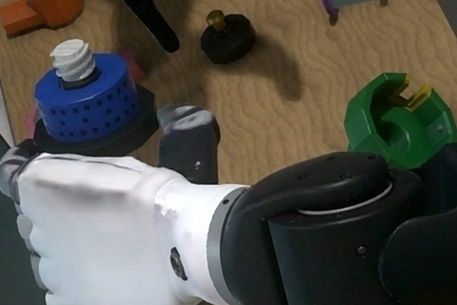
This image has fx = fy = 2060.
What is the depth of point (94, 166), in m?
0.951
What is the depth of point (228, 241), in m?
0.876
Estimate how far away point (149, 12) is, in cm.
107.3
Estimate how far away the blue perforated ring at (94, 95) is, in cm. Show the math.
Real size ≈ 4.9 cm
Opposite edges: (41, 116), (133, 81)
Size in pixels = √((133 - 41)² + (116 - 81)²) = 98 px
Distance = focal length · real size / size in pixels = 2060 · 4.9 / 98 = 103.0 cm
